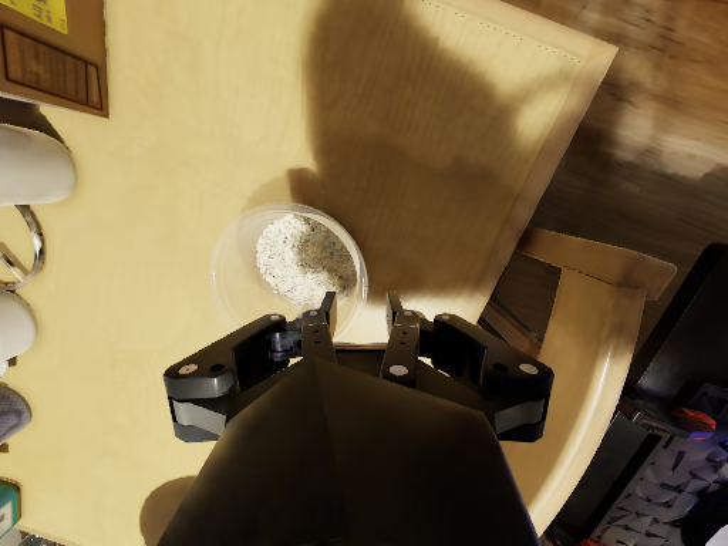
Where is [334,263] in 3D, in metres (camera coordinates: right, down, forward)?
(-0.031, -0.010, 0.302)

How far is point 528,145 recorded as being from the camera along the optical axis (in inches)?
10.86

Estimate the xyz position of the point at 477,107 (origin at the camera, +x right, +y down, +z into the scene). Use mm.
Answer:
(106, -156, 271)

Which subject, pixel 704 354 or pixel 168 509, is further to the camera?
pixel 168 509

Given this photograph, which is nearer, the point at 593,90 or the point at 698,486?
the point at 593,90

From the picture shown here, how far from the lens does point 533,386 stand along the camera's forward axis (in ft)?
0.32

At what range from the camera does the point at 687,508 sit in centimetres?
34.8

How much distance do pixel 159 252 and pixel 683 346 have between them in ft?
1.93

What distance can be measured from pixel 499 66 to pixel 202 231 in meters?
0.34

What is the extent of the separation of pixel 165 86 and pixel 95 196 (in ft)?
0.48

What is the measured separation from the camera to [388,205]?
0.983ft

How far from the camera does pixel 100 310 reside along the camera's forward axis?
35.8 cm

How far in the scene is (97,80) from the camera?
276 mm

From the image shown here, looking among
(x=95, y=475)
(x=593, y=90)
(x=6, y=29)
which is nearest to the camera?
(x=6, y=29)

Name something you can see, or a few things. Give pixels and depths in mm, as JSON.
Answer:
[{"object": "metal holder stand", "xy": [20, 208], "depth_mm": 320}, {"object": "clear bowl", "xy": [236, 250], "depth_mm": 270}]

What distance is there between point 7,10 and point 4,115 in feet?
0.53

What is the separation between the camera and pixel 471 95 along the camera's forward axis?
0.27 m

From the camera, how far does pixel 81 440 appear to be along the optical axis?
41.6cm
